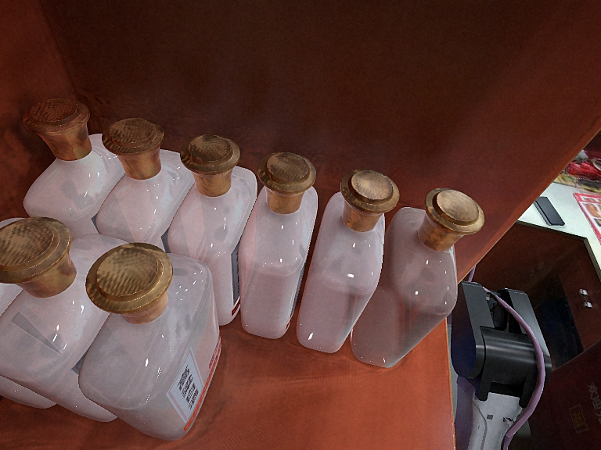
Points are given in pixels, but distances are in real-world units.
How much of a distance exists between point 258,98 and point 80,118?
0.276 feet

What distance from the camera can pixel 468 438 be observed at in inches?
16.74

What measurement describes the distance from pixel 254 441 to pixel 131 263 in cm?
14.0

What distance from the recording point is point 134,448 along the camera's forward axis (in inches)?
7.45

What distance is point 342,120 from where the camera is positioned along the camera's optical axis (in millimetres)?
175

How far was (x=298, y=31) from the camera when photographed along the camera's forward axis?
0.15m

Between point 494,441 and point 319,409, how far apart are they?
13.14 inches

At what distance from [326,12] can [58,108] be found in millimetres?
129

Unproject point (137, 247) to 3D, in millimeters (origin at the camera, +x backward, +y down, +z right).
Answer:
(-122, 8, -57)

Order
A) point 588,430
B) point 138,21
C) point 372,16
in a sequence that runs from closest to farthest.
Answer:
point 372,16, point 138,21, point 588,430

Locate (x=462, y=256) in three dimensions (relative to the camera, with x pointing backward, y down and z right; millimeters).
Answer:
(-232, 21, 108)

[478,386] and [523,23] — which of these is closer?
[523,23]

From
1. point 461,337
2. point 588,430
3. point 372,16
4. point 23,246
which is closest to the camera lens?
point 23,246

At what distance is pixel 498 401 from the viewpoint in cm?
41.2

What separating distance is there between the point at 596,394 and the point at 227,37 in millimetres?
1435

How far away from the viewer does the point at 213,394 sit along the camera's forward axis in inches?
8.29

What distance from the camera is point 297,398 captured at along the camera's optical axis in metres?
0.21

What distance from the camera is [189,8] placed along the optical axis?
0.492 feet

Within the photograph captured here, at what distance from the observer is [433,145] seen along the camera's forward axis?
17.5 centimetres

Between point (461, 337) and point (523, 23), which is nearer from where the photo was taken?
point (523, 23)

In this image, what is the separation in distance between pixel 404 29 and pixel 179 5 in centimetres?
9.6

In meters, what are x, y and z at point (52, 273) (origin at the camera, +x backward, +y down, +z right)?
(-0.122, 0.017, -0.087)
